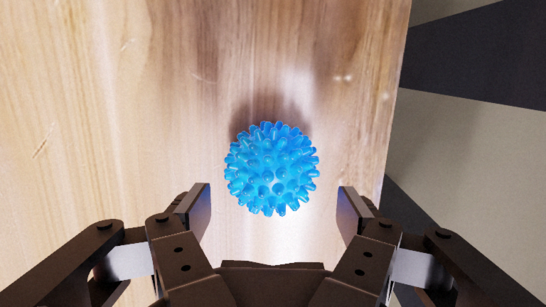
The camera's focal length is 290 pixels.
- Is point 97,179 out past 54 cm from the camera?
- no
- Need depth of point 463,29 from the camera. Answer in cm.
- 49.0 cm
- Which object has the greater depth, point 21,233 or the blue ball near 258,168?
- point 21,233
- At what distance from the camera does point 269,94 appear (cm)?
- 22.2 cm
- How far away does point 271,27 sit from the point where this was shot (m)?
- 0.208 m
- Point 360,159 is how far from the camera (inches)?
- 9.3 in
